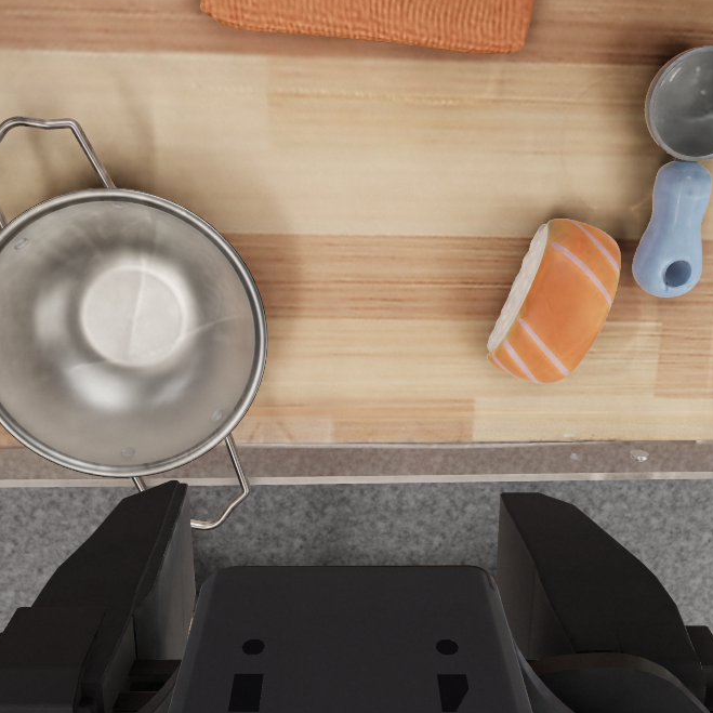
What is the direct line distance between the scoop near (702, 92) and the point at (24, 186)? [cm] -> About 23.2 centimeters, straight-line.
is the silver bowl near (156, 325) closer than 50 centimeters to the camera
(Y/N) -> Y
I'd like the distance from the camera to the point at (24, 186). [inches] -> It's roughly 11.6 inches from the lens.
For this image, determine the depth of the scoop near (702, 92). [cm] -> Roughly 30.2 centimeters.
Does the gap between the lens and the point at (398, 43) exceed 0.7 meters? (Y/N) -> N
